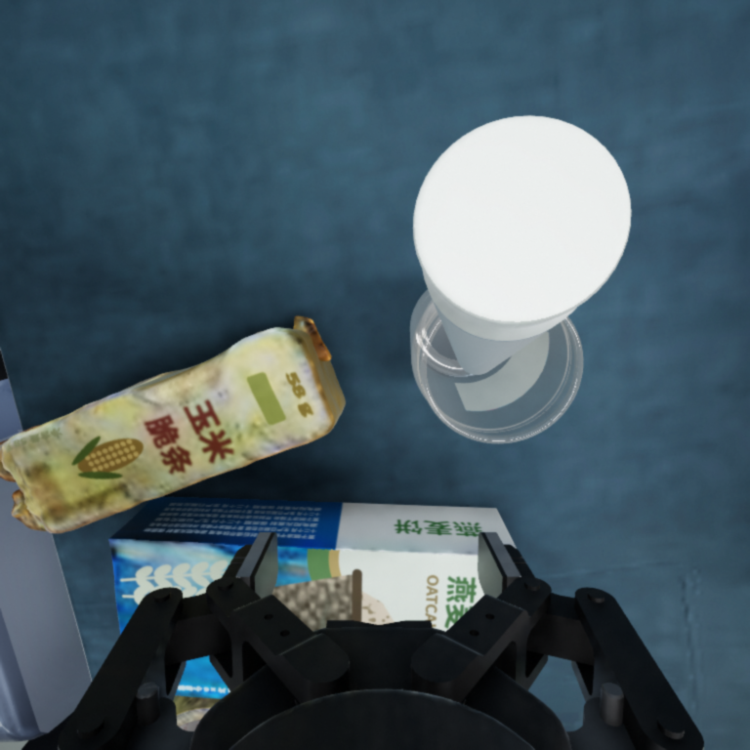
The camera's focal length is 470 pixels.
Q1. The point at (x=677, y=483), left of the hand or right of it?
A1. right

Q2. Is the separation between the yellow snack pack seen at (x=277, y=398) and the tool tip below 10 centimetres? Write 1 for yes and 0 for no.
A2. 1

Q3. Left/right offset of the point at (x=576, y=62) with respect to the end effector? (in cm) A rough figure will do.
A3. 10 centimetres to the right

Q4. What's the distance from my viewpoint to the point at (x=390, y=431)? (in cm) A rough figure will do.
A4. 27 centimetres

Q5. The point at (x=390, y=431) relative to the end effector axis, up/down, as seen from the wrist camera? (in cm) A rough figure will do.
A5. 3 centimetres up

Q6. What is the remaining forward travel for the fingers to reach the point at (x=677, y=483)? (in cm) A rough figure will do.
A6. 6 centimetres

